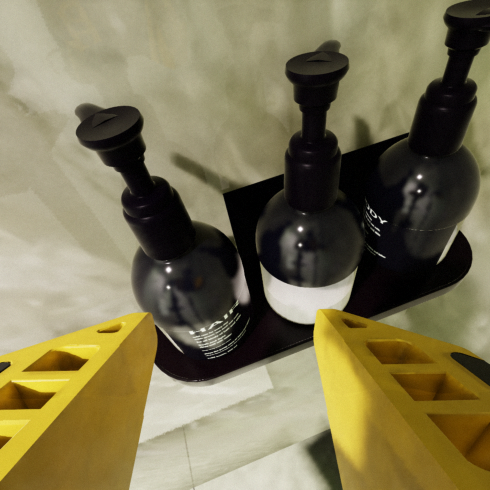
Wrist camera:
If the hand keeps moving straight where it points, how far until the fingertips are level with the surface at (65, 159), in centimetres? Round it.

10 cm

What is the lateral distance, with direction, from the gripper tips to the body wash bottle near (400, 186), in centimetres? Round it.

10 cm right

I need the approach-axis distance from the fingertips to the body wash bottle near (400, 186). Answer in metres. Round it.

0.11 m

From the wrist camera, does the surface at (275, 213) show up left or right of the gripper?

right

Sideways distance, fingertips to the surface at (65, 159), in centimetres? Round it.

9 cm left

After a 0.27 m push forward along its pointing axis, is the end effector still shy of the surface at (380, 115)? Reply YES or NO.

NO

